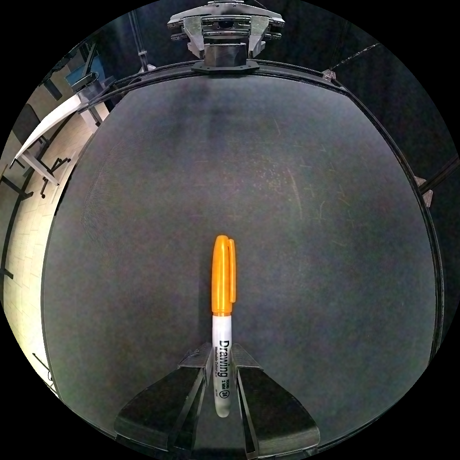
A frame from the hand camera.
Question: Is the arm lined up on the orange pen cap @ (223, 279), give or take 3.4 cm?
Answer: No.

Question: Depth of the orange pen cap @ (223, 279) from the viewer in centimetres?
Answer: 10

